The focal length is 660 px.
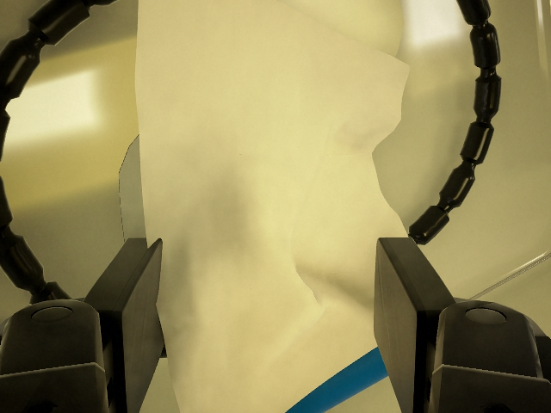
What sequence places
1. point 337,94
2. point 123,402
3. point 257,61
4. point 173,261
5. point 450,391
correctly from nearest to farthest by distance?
point 450,391 < point 123,402 < point 173,261 < point 257,61 < point 337,94

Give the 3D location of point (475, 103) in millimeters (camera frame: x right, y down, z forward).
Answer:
(73, -37, 240)

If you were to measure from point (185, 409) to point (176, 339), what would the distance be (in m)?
0.013

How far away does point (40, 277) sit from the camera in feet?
0.589

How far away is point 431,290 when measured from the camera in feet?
0.335

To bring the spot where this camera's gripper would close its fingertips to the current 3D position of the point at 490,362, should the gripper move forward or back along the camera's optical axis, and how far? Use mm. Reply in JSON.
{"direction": "back", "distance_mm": 61}

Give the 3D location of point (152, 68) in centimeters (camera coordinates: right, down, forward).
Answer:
(-2.4, -2.7, 13.1)

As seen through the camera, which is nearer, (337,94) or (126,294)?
(126,294)

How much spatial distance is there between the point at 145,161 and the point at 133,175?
0.220 ft

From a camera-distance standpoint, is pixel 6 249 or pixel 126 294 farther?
pixel 6 249

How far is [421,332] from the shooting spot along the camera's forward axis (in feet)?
0.311

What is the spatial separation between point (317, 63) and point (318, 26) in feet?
0.033

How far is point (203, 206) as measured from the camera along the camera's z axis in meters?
0.157

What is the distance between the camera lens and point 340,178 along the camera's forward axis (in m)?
0.215

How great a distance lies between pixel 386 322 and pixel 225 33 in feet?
0.258

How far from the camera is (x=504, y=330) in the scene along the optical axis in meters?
0.082

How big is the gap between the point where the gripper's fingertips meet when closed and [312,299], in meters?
0.047

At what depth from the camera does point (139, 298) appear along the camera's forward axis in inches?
4.23

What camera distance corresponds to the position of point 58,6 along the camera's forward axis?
16.6 centimetres

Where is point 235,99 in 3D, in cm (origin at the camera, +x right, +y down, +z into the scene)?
(-1.0, -2.7, 16.7)

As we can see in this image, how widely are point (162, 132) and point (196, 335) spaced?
0.046 m

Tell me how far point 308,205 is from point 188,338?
0.079m

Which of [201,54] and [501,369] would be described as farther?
[201,54]

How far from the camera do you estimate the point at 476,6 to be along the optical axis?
218 millimetres

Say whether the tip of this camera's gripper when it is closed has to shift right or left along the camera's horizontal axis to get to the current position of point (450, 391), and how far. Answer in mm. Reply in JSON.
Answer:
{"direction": "right", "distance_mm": 17}

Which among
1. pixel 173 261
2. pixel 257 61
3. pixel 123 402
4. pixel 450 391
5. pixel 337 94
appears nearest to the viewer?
pixel 450 391

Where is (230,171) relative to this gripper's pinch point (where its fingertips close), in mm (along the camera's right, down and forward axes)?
(-11, -24, 37)
